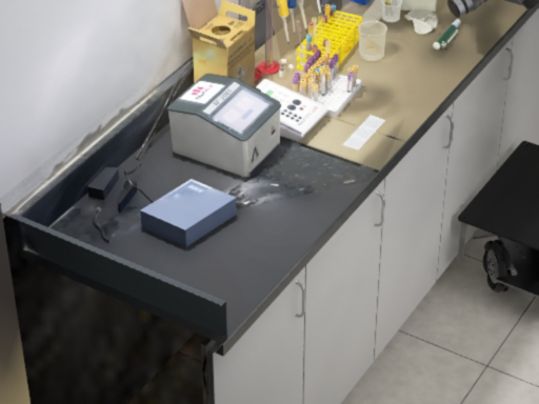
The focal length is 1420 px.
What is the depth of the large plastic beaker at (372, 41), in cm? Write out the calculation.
Actual size ≈ 12.1 cm
Edge pixels: (372, 20), (372, 60)
Size in pixels = 60 − 20 = 40 px
Depth = focal length × actual size ÷ size in pixels = 1420 × 12.1 ÷ 40 = 429.6 cm
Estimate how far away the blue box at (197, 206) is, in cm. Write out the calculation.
Actual size ≈ 20.2 cm
Edge pixels: (155, 233), (223, 191)
Size in pixels = √((223 − 155)² + (233 − 191)²) = 80 px
Depth = focal length × actual size ÷ size in pixels = 1420 × 20.2 ÷ 80 = 358.6 cm
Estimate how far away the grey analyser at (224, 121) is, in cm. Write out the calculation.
Actual size ≈ 31.1 cm
Edge pixels: (170, 103), (279, 141)
Size in pixels = √((279 − 170)² + (141 − 103)²) = 115 px
Depth = focal length × actual size ÷ size in pixels = 1420 × 31.1 ÷ 115 = 384.0 cm
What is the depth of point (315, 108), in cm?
389.6
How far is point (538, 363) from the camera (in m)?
4.450
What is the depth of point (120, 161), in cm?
376.4
